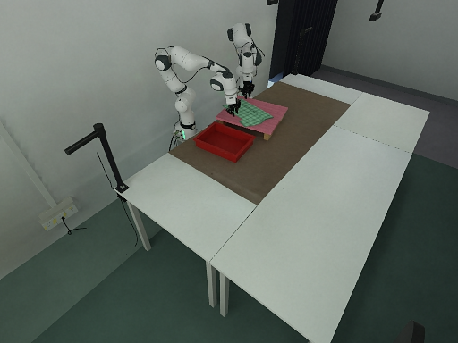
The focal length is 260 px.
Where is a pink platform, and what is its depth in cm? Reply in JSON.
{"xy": [224, 115], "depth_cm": 214.6}
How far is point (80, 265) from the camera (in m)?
2.062
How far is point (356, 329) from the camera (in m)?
1.776
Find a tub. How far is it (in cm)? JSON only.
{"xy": [211, 138], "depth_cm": 206.9}
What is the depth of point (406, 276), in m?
2.054
